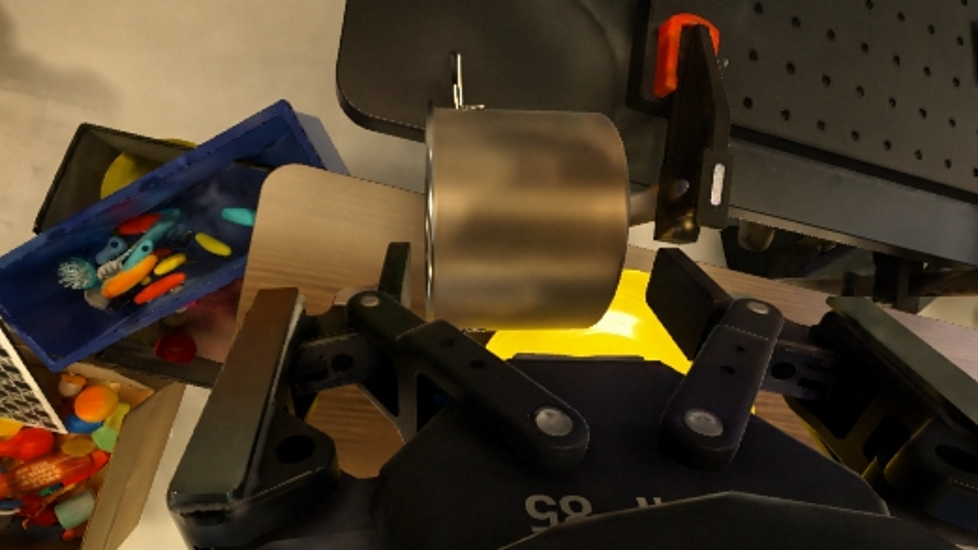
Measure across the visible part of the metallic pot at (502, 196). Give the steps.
Actual size: about 6.8 cm
Opposite edges: (424, 191), (630, 191)
Apparent size = 630 - 424 = 206 px
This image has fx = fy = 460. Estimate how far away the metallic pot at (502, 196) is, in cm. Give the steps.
Distance from the camera = focal length * actual size / apparent size = 460 * 6.8 / 206 = 15.2 cm
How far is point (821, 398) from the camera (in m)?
0.12
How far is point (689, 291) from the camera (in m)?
0.14
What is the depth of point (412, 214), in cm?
23.6
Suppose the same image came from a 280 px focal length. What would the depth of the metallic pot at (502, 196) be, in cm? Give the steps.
Distance from the camera = focal length * actual size / apparent size = 280 * 6.8 / 206 = 9.2 cm
